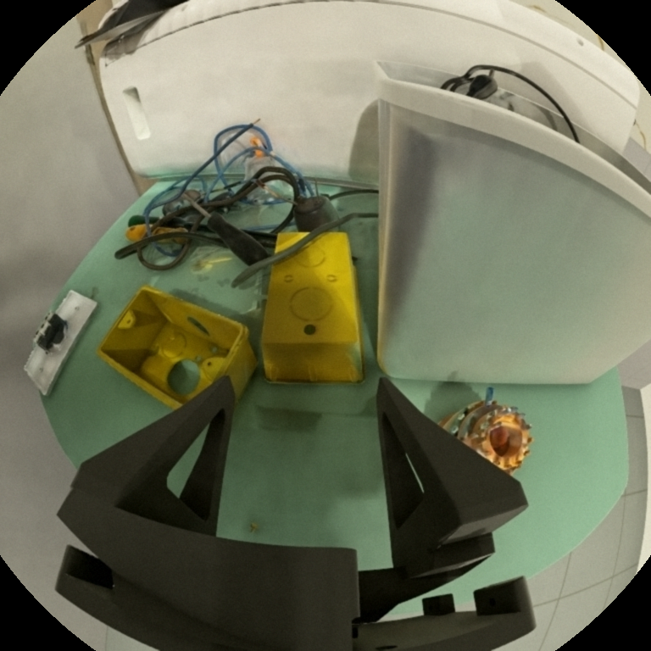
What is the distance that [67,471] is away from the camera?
442 millimetres

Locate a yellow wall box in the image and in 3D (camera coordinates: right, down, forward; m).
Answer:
[311, 282], at (-0.009, -0.028, 0.178)

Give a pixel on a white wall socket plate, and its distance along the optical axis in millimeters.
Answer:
(55, 351), 195 millimeters

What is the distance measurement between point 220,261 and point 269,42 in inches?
9.28

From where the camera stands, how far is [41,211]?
0.316 meters

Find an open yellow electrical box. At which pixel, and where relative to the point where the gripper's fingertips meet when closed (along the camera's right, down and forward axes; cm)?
(160, 320), offset (-13.1, -3.1, 8.7)

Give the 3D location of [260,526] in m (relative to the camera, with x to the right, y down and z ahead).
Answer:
(-0.040, 0.126, 0.136)

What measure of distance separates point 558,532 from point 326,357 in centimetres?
23.5

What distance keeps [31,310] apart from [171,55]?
57.0 cm

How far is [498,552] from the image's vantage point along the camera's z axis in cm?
11.6

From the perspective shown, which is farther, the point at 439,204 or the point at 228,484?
the point at 228,484

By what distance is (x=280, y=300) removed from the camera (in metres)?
0.171

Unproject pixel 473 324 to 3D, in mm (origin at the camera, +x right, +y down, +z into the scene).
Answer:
(75, -1, 125)

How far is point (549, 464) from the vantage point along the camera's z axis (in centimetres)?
14.5

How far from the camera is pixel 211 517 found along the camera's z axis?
0.083 meters

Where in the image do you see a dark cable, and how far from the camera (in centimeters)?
(285, 253), 17.6 centimeters

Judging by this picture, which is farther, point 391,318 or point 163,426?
point 391,318

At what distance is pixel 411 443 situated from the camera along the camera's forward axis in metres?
0.071

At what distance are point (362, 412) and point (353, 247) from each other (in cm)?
16.0

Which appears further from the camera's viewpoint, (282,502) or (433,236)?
(282,502)

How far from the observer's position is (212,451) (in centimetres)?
9.7
